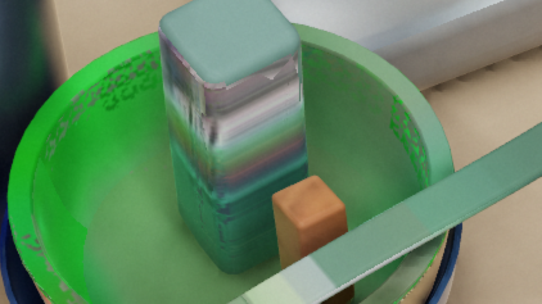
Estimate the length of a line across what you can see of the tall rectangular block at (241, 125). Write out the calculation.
Physical size ≈ 4.6 cm
Opposite edges: (168, 132), (305, 120)
Apparent size = sqrt((305 - 168)^2 + (132 - 120)^2) = 138 px
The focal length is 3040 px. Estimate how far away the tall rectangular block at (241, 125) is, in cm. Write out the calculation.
Distance = focal length * physical size / apparent size = 3040 * 4.6 / 138 = 101.3 cm
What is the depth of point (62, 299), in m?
0.947
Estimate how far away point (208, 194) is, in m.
0.983
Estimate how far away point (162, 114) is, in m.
1.030
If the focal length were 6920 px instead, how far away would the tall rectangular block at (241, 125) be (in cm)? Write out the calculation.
Distance = focal length * physical size / apparent size = 6920 * 4.6 / 138 = 230.7 cm
